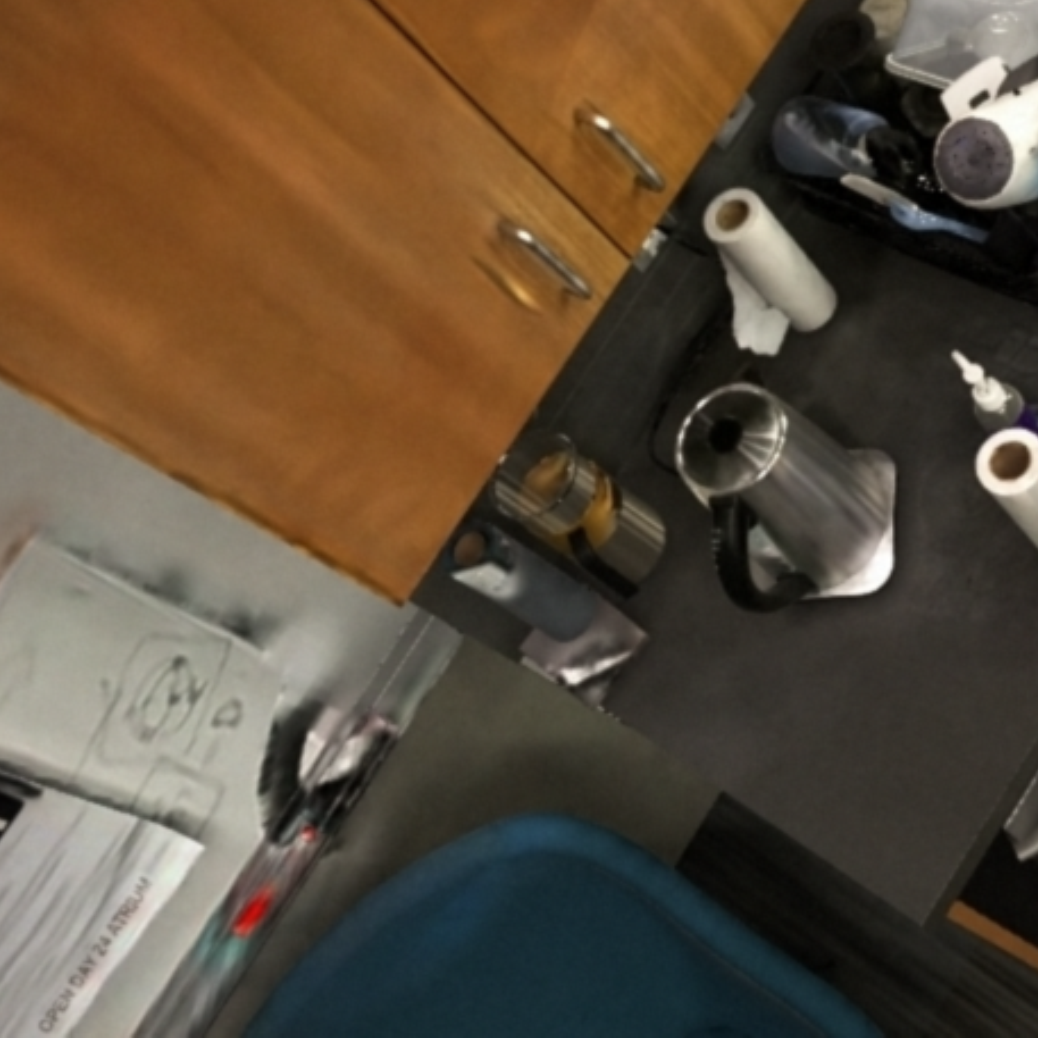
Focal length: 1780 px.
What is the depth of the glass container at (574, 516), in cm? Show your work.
True size: about 9.6 cm
Edges: (553, 547), (606, 472)
Size in the image = sqrt((606 - 553)^2 + (547 - 472)^2) = 92 px
Depth = focal length * true size / size in the image = 1780 * 9.6 / 92 = 185.7 cm
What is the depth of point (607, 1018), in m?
2.231
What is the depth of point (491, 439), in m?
1.455
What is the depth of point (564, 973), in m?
2.188
